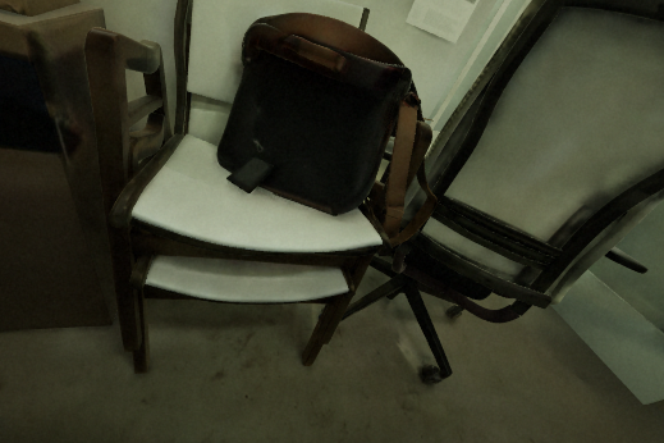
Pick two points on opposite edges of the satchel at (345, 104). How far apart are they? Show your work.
Physical span ≈ 34.8 cm
Opposite edges: (308, 207), (371, 36)
Span in the image = sqrt((371 - 308)^2 + (207 - 36)^2) = 182 px
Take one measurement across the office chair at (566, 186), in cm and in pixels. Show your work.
Physical span ≈ 46.9 cm
Opposite edges: (452, 113), (632, 229)
Span in the image = sqrt((632 - 452)^2 + (229 - 113)^2) = 214 px
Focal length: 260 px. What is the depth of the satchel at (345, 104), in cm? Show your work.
Distance from the camera = focal length * physical span / span in the image = 260 * 34.8 / 182 = 49.7 cm
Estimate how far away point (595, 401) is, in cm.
112.4
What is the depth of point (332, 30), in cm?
51.8
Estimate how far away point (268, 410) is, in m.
0.756
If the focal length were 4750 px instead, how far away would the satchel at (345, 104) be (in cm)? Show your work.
Distance from the camera = focal length * physical span / span in the image = 4750 * 34.8 / 182 = 908.2 cm
